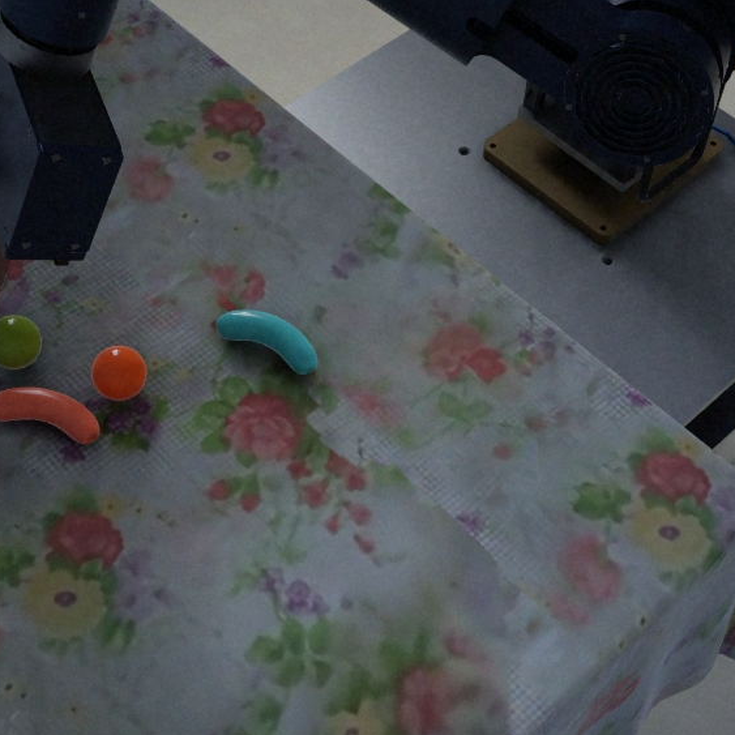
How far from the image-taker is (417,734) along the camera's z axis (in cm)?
75.0

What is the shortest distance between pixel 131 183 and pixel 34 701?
373mm

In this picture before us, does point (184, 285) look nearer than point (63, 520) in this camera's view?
No

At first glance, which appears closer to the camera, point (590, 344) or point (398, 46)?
point (590, 344)

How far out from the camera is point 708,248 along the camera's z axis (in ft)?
4.566

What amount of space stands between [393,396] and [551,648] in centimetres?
18.5

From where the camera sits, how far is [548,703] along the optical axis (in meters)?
0.762

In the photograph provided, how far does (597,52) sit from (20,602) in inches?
16.64

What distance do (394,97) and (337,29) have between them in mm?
700

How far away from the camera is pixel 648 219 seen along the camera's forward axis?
4.630 feet

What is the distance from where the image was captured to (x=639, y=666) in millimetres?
829

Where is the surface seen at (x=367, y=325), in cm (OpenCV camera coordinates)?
(0.0, -2.7, 90.4)

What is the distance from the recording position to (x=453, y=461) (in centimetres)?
84.7

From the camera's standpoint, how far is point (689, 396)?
50.70 inches

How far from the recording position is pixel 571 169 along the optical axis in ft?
4.684

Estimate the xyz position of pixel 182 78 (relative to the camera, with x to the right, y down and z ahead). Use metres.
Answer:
(-0.134, -0.208, 1.027)

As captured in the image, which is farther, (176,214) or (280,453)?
(176,214)
